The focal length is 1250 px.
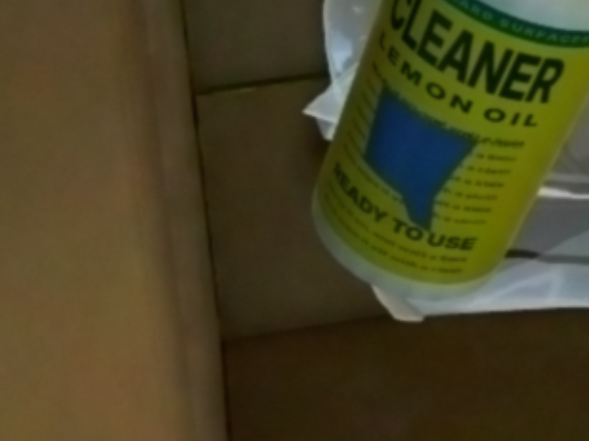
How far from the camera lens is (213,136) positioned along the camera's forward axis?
1.442 feet

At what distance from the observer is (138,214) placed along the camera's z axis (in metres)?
0.167

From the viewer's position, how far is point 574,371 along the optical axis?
432 mm

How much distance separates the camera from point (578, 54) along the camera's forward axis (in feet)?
1.067

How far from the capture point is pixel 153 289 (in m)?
0.172

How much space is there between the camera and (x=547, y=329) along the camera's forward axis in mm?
459

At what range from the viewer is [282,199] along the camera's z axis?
0.454 m

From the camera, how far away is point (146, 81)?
164 millimetres

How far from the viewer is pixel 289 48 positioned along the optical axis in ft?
1.424

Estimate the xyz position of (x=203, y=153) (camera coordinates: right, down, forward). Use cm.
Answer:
(-3.2, -2.4, 44.2)
